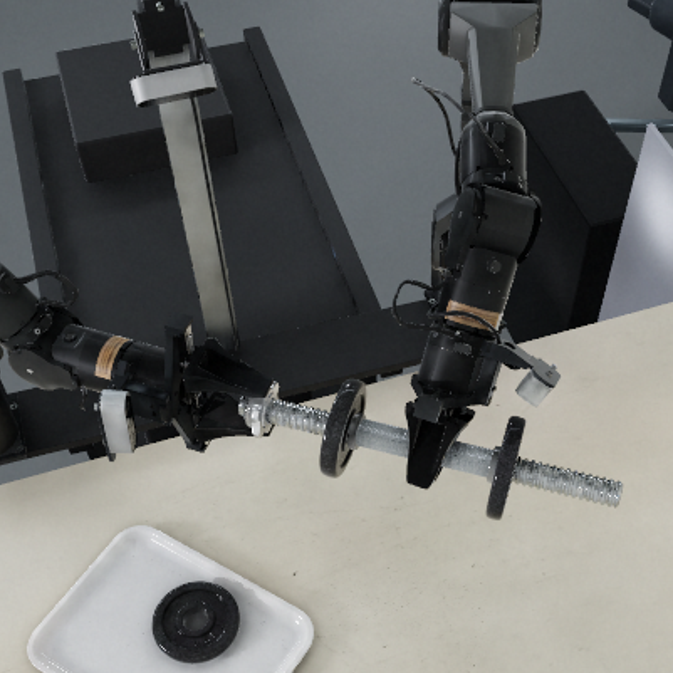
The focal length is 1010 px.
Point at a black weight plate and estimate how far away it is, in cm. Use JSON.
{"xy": [220, 613], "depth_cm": 109.1}
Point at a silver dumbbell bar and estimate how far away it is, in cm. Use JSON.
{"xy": [594, 489], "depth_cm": 87.2}
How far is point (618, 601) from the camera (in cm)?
112.0
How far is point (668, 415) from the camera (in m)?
1.269
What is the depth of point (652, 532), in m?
1.171
